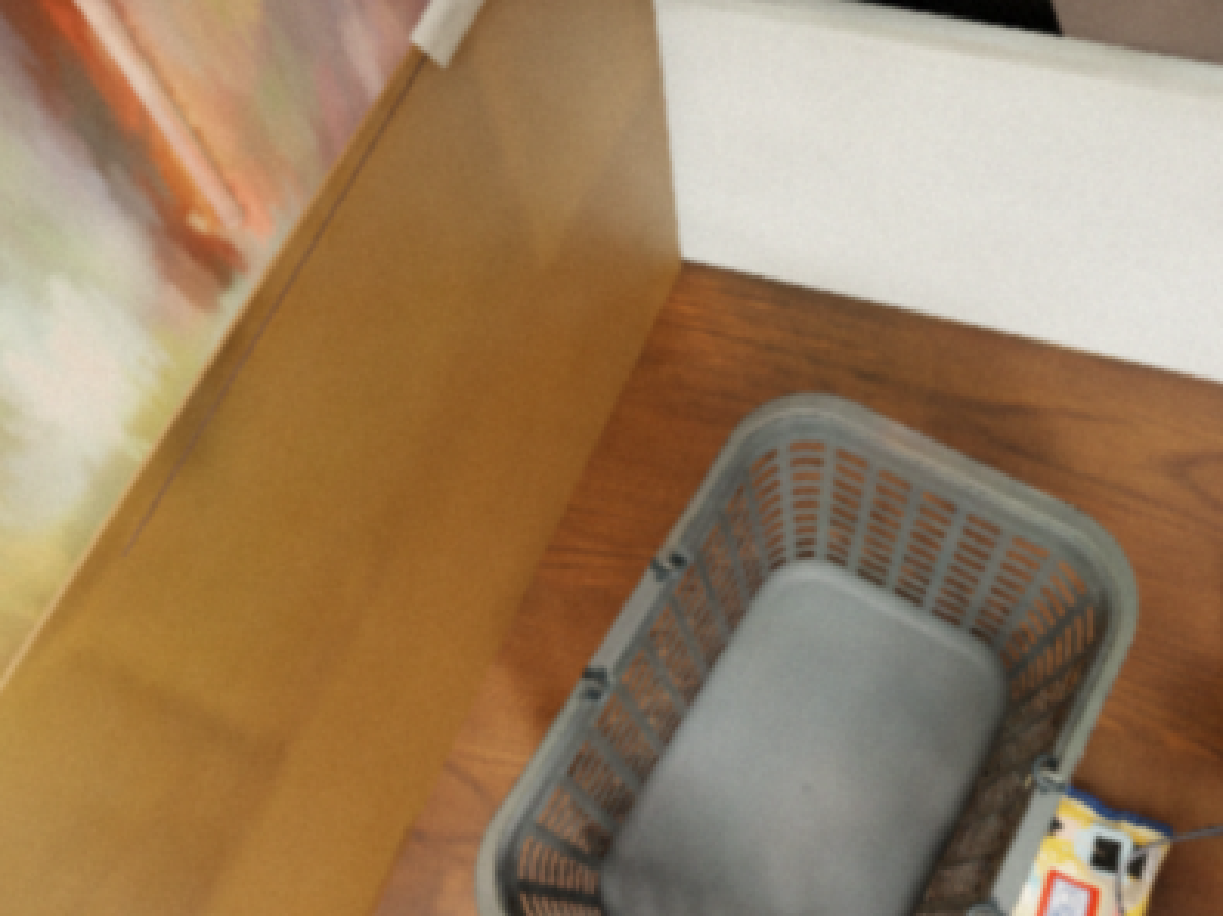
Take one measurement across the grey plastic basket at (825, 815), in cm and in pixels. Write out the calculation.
Real size ≈ 30.5 cm
Opposite edges: (588, 662), (1027, 881)
Apparent size = √((1027 − 588)² + (881 − 662)²) = 491 px
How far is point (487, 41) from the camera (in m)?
0.737
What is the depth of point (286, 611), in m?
0.724
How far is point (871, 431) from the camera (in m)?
0.885
